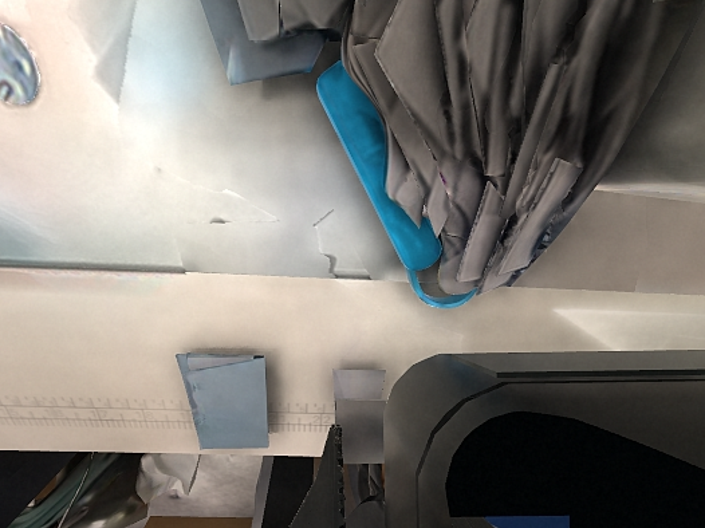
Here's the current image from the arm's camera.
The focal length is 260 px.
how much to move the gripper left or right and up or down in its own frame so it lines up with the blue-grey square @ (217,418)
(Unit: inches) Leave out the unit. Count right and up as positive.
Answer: -2.9, -0.4
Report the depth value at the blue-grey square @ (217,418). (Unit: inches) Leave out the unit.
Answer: 5.5
